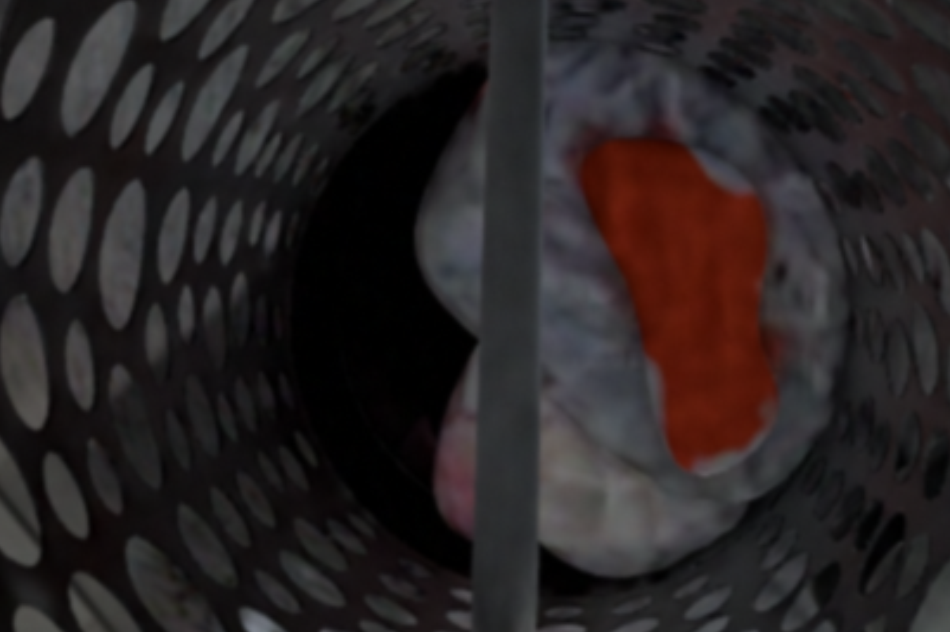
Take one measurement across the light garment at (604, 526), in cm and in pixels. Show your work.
Actual size ≈ 6.3 cm
Edges: (582, 570), (634, 468)
Size in pixels = √((634 - 582)² + (570 - 468)²) = 114 px
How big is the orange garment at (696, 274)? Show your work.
Actual size ≈ 16.4 cm
Edges: (652, 137), (753, 451)
Size in pixels = √((753 - 652)² + (451 - 137)²) = 330 px
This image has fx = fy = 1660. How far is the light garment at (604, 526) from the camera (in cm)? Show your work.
Distance = focal length · actual size / size in pixels = 1660 · 6.3 / 114 = 91.7 cm
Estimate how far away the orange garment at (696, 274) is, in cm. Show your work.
Distance = focal length · actual size / size in pixels = 1660 · 16.4 / 330 = 82.5 cm
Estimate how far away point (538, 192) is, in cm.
11.3
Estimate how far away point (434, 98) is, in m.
0.912
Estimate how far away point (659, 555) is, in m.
0.880
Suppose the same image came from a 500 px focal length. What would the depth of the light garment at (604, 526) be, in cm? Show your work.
Distance = focal length · actual size / size in pixels = 500 · 6.3 / 114 = 27.6 cm
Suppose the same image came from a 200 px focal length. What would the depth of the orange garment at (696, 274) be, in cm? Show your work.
Distance = focal length · actual size / size in pixels = 200 · 16.4 / 330 = 9.9 cm
